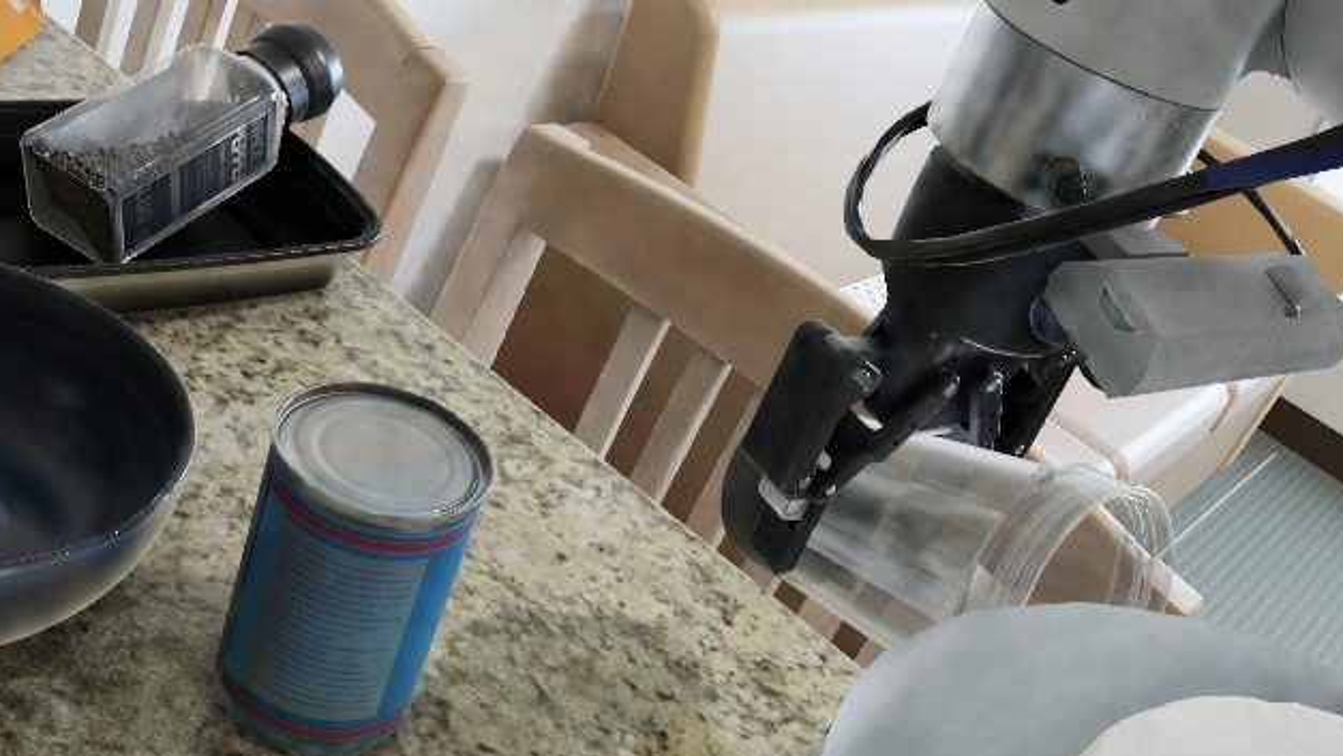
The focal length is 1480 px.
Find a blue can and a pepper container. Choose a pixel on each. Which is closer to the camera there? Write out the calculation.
Blue can: pixel (386, 536), depth ≈ 47.1 cm
Pepper container: pixel (121, 163), depth ≈ 68.6 cm
Depths: 47.1 < 68.6
Answer: blue can
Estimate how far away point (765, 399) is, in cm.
52.9
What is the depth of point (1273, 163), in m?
0.405
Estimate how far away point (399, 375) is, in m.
0.739
